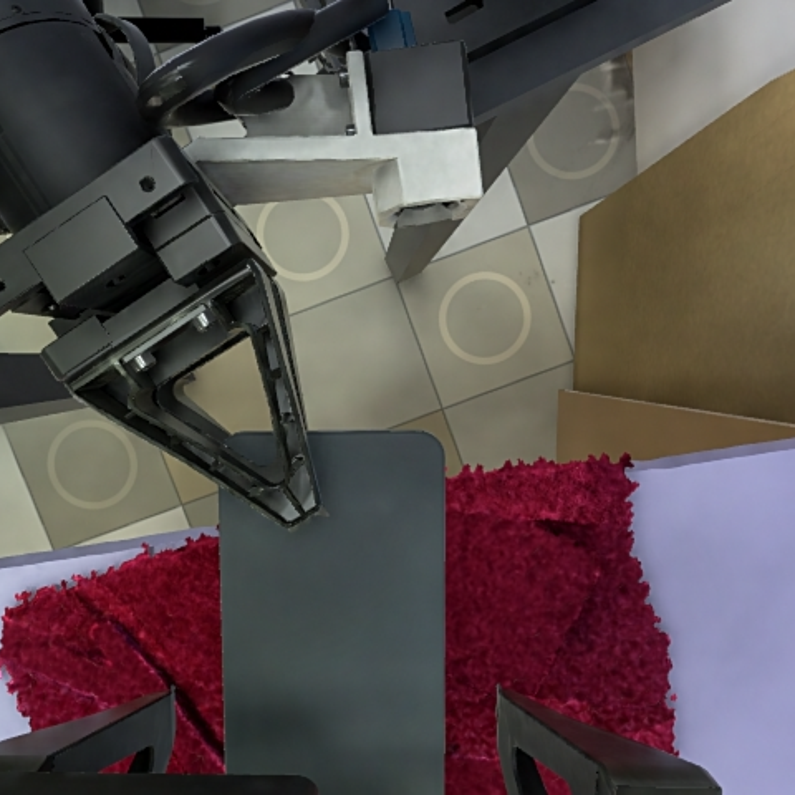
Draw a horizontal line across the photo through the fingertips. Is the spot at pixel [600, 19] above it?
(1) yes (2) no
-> (1) yes
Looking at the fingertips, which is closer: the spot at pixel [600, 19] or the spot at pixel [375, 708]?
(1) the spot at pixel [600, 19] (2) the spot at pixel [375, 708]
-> (2) the spot at pixel [375, 708]
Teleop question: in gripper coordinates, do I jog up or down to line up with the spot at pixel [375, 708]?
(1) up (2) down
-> (2) down
